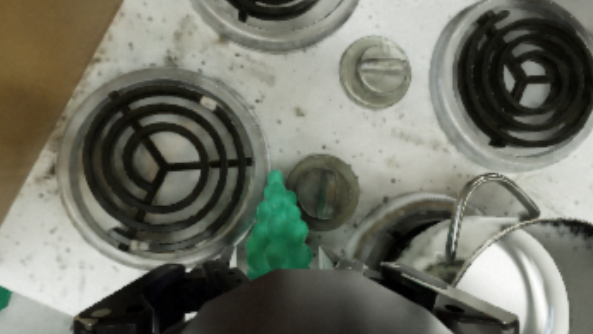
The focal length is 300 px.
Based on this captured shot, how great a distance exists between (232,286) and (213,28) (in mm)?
174

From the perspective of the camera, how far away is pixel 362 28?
22.8cm

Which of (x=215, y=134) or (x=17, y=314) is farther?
(x=17, y=314)

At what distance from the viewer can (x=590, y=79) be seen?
0.818 feet

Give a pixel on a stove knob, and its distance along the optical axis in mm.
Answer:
[374,69], 209 mm

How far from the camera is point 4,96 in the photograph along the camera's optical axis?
0.130 metres

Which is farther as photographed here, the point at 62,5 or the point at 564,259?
the point at 564,259

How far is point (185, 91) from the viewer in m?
0.180

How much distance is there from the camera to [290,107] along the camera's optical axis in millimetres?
213

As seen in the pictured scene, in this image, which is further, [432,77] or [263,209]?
[432,77]

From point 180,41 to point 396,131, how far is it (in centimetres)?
16.6

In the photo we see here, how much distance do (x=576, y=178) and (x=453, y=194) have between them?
0.104 meters

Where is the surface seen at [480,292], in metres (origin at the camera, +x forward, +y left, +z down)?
(0.217, -0.119, 0.083)

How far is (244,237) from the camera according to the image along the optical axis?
0.664 ft

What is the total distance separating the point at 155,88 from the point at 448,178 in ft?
0.705

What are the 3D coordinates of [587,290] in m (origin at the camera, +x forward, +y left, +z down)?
(0.203, -0.169, 0.073)

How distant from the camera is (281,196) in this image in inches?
7.22

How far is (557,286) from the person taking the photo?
0.218 m

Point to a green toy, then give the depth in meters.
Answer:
[278, 249], 0.167 meters
